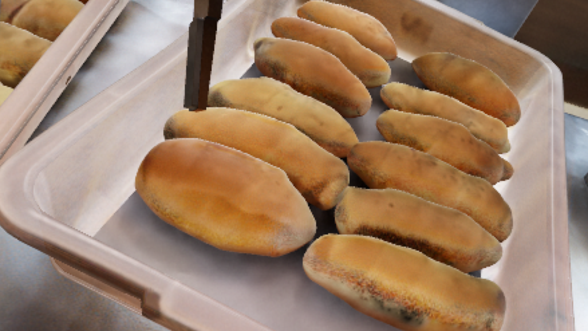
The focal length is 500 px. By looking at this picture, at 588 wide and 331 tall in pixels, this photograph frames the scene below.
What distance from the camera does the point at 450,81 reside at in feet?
1.893

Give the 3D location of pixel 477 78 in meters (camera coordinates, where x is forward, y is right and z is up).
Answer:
(0.568, 0.215, 0.099)

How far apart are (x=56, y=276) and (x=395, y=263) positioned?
0.227 m

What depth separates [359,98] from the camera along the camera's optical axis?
50.2 cm

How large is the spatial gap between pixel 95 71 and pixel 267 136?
0.606ft

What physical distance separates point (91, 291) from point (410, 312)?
215 millimetres

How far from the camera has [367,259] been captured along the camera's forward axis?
0.352 metres

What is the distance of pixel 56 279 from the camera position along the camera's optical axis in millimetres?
336

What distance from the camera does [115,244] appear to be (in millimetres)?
360

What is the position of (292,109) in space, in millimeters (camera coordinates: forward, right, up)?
(456, 2, 50)

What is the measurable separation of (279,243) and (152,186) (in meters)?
0.098

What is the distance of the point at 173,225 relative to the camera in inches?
14.60

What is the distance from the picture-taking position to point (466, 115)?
0.532 meters

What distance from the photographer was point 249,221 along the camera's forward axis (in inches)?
14.03

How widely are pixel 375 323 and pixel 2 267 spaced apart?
25.4cm

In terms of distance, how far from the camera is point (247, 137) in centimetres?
40.8

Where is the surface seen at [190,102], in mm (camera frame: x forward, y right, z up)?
(245, -47, 29)
